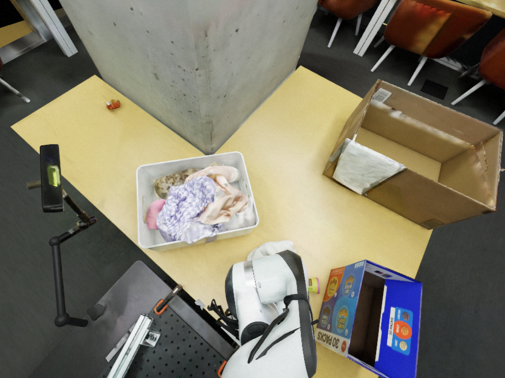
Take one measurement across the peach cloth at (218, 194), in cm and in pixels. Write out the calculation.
Actual size ≈ 19.8 cm
Endpoints: (208, 167), (228, 220)
Apparent size = √((228 − 208)² + (220 − 167)²) = 57 px
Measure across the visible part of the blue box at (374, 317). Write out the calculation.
Actual size ≈ 25.4 cm
Endpoints: (362, 366), (387, 268)
Apparent size = √((387 − 362)² + (366 − 268)²) = 101 px
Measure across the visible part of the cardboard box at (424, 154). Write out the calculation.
Actual size ≈ 45.2 cm
Endpoints: (399, 215), (444, 106)
Apparent size = √((444 − 399)² + (215 − 106)²) = 118 px
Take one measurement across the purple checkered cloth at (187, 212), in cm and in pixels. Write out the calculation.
Actual size ≈ 19.9 cm
Endpoints: (183, 184), (192, 243)
Apparent size = √((192 − 183)² + (243 − 184)²) = 60 px
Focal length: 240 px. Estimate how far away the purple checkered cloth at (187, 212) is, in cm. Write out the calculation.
Distance from the camera = focal length × actual size / apparent size = 240 × 19.9 / 60 = 79.6 cm
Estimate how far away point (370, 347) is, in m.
0.74
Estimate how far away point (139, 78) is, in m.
0.93
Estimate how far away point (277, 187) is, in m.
1.01
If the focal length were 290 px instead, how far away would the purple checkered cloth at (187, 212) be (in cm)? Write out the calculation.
Distance from the camera = focal length × actual size / apparent size = 290 × 19.9 / 60 = 96.2 cm
